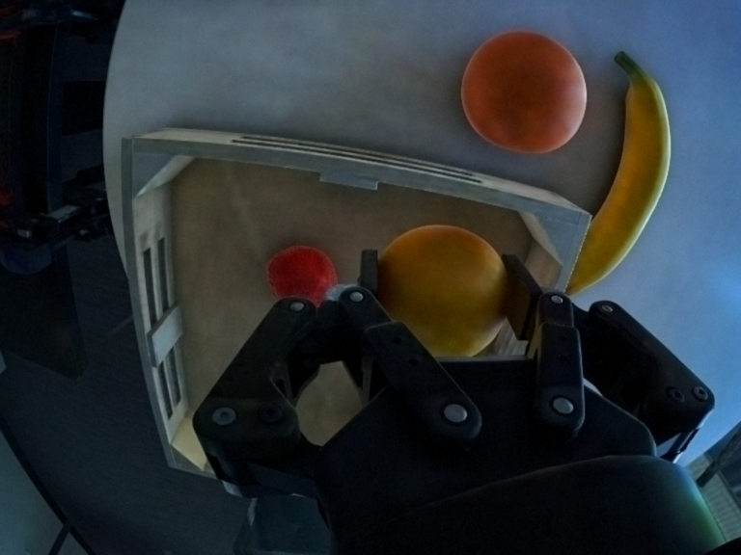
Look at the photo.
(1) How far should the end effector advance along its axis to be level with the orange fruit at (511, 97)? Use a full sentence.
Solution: The orange fruit at (511, 97) lies ahead of the gripper tips, along the gripper axis, by 3.4cm.
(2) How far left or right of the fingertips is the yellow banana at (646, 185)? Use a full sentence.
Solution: To line the gripper up with the yellow banana at (646, 185), it needs to move 15.4cm right.
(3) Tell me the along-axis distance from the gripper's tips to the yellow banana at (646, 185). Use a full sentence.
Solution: Moving straight along its axis, the tool tip reaches the level of the yellow banana at (646, 185) after 5.9cm.
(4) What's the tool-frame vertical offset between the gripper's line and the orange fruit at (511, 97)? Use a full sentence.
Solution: From the hand camera's perspective, the orange fruit at (511, 97) is offset from the gripper centerline by 7.9cm up.
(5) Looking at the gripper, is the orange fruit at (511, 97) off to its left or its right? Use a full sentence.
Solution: For alignment with the orange fruit at (511, 97), the direction of travel is right.
